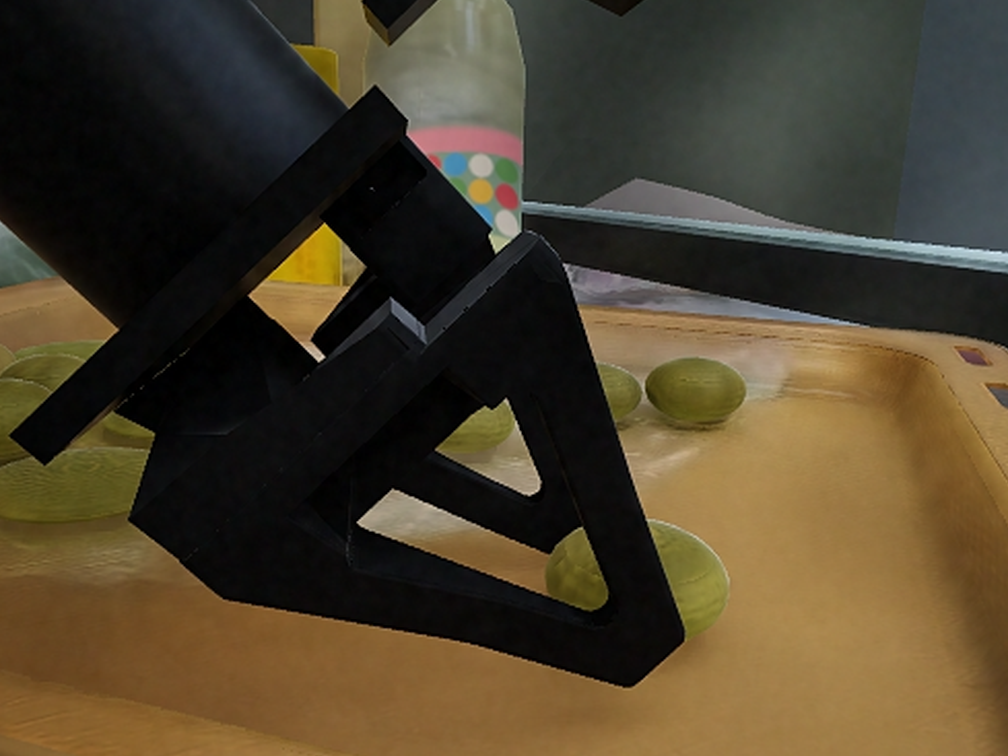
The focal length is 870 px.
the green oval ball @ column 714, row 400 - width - 1in.
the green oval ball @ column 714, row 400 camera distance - 12in.
